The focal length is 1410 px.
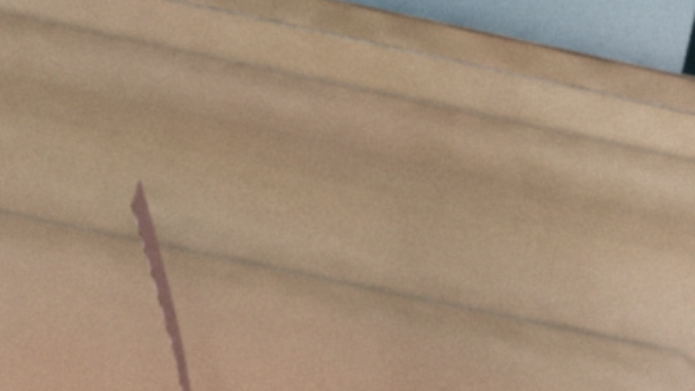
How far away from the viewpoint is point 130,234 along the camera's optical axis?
190 mm

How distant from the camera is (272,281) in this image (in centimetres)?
19.1

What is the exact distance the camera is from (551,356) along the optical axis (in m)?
0.197

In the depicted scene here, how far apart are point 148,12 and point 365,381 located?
0.191 feet

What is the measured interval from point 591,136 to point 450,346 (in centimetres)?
3.4

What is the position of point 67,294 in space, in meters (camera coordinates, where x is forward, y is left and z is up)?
(0.189, 0.038, -0.013)

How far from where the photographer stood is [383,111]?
0.194 m

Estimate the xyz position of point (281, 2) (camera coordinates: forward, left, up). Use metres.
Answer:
(0.189, 0.009, 0.026)

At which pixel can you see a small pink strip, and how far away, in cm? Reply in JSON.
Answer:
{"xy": [165, 302], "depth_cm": 15.8}

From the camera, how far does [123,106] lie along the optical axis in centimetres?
19.0

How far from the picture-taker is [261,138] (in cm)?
19.2

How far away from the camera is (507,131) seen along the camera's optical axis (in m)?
0.197

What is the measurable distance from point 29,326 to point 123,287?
0.045ft

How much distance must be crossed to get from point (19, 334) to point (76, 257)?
0.52 inches

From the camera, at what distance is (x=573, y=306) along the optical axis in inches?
7.78
